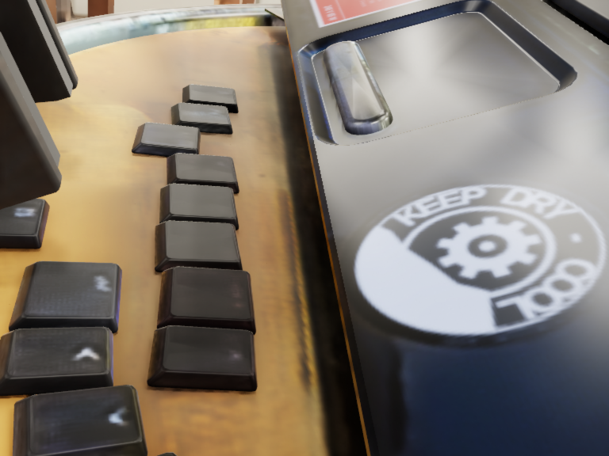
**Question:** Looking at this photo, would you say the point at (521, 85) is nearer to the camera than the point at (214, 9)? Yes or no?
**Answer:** Yes

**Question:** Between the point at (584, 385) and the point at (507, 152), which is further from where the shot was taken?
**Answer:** point at (507, 152)

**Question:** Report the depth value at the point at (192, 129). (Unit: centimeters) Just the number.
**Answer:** 19.5

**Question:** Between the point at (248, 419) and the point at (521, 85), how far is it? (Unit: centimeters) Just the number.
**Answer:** 9.4

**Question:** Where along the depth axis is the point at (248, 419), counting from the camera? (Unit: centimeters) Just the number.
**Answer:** 10.7

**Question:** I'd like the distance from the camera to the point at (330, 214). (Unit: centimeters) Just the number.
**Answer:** 12.0

